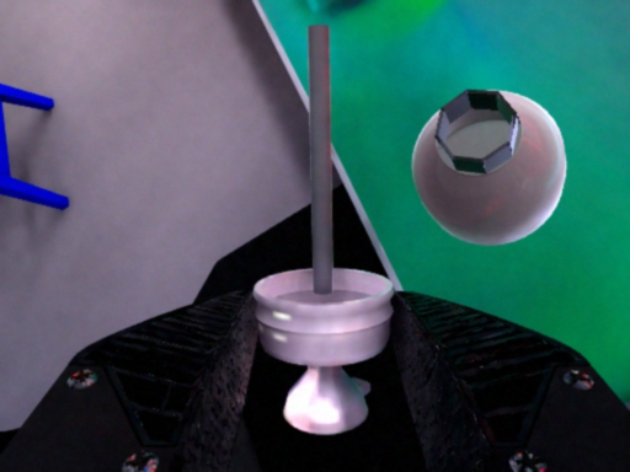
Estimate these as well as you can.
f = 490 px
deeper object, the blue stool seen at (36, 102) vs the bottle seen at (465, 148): The blue stool
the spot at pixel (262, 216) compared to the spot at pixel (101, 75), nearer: The spot at pixel (262, 216)
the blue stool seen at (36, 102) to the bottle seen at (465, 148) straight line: 5 feet
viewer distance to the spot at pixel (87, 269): 4 feet
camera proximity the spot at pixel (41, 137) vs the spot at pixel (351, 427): The spot at pixel (351, 427)
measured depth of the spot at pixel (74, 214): 5 feet
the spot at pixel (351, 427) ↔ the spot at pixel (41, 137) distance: 6 feet
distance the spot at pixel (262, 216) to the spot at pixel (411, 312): 4 feet
